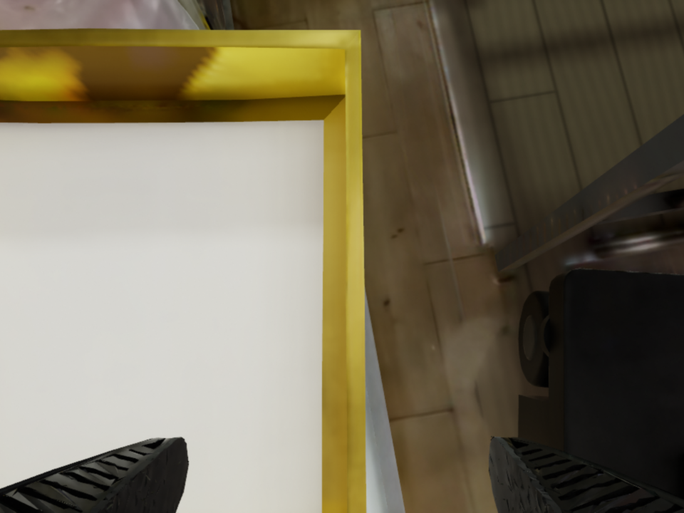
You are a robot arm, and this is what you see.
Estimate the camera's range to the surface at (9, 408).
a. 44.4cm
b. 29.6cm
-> b
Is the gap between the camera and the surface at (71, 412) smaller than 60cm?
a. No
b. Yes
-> b
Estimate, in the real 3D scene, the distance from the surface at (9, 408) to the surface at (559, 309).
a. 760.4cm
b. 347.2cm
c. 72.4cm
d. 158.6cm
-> c
